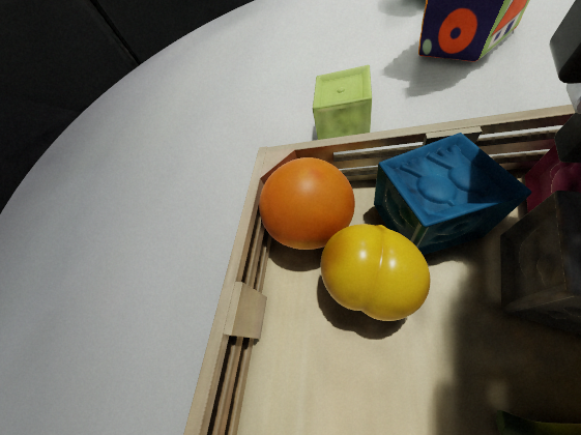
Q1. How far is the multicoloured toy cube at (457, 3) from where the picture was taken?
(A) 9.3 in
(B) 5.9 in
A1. (A)

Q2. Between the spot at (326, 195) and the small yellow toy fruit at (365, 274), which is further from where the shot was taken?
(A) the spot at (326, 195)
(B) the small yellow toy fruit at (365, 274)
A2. (A)

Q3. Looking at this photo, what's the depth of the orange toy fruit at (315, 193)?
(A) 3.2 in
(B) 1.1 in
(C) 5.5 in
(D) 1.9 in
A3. (C)

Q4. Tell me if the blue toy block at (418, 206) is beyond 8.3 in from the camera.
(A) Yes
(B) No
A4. (B)

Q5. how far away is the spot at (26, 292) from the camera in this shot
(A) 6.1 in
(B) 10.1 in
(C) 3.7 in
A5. (B)

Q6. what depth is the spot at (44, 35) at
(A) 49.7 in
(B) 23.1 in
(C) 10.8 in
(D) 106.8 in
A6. (B)

